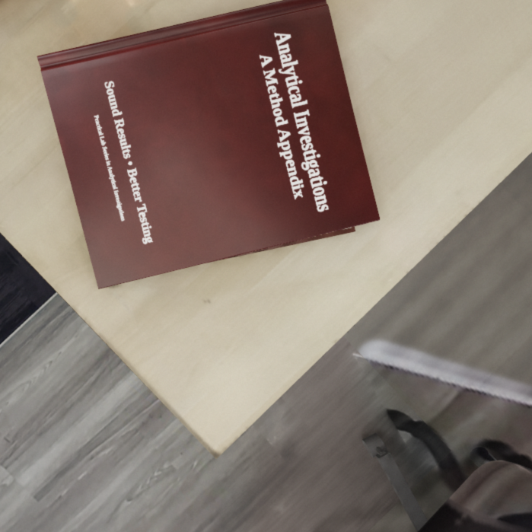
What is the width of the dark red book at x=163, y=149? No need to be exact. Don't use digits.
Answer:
twenty-four centimetres
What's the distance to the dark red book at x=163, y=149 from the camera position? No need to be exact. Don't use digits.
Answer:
thirty centimetres
